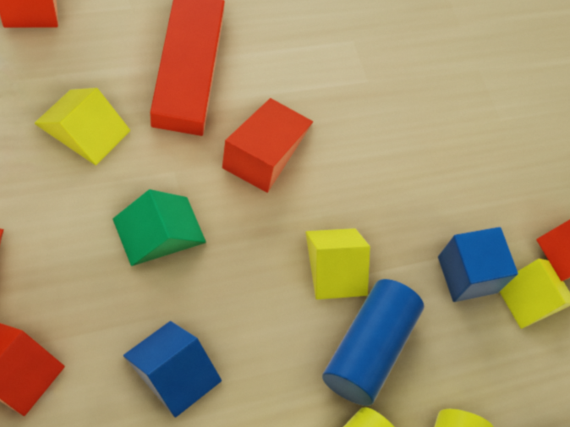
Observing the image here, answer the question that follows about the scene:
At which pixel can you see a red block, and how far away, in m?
[563, 243], 0.430 m

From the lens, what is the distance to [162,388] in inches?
14.29

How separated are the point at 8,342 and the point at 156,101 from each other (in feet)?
0.502

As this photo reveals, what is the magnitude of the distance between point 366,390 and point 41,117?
229 millimetres

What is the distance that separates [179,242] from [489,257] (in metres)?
0.164

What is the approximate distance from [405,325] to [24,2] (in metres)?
0.271

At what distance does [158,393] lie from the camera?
0.364 m

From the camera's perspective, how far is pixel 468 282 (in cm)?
39.5

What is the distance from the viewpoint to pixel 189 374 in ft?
1.213

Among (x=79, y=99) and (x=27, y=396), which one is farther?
(x=79, y=99)

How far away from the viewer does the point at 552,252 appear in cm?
43.1

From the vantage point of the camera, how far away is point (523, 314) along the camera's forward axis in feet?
1.365

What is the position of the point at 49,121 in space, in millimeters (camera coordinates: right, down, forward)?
(-123, -47, 422)

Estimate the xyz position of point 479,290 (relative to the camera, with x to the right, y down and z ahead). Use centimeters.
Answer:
(10.7, 4.2, 40.9)

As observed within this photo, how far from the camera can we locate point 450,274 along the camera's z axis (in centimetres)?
41.6

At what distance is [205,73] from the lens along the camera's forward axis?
1.470 feet
